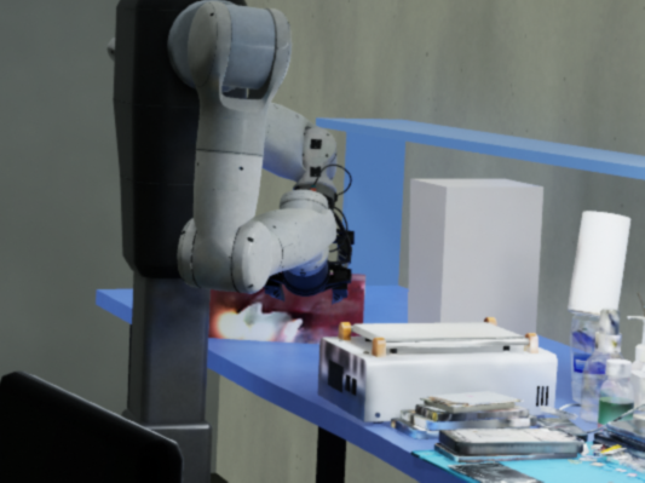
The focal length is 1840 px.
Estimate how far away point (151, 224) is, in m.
2.648
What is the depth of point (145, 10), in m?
2.591
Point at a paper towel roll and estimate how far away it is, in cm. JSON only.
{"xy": [594, 264], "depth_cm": 265.0}
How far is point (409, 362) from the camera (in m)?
2.492
